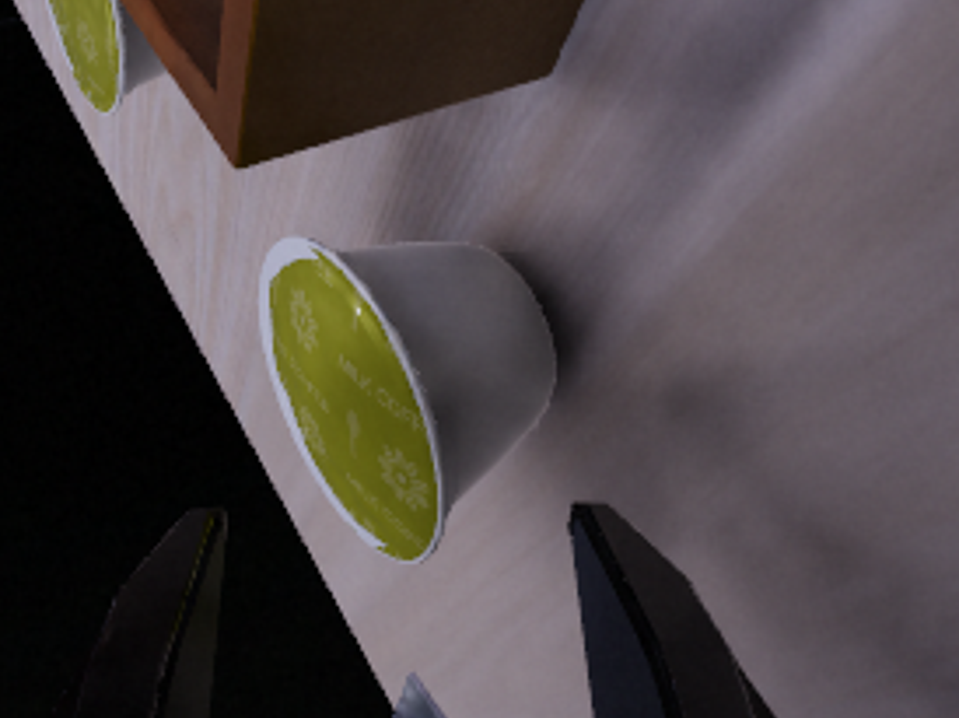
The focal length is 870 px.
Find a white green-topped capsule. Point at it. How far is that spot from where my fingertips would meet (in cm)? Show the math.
Where the fingertips would meet: pixel (406, 513), depth ≈ 11.8 cm
White green-topped capsule: pixel (435, 320), depth ≈ 12.3 cm
Ahead = object depth - fingertip depth = 12.3 - 11.8 = 0.5 cm
Right of the fingertips ≈ 0.4 cm
Down from the fingertips ≈ -2.6 cm
Total distance = sqrt(ahead^2 + right^2 + down^2) = sqrt(0.5^2 + 0.4^2 + (-2.6)^2) = 2.7 cm
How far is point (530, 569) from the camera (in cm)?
17.2
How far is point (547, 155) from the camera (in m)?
0.130
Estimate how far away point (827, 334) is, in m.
0.100
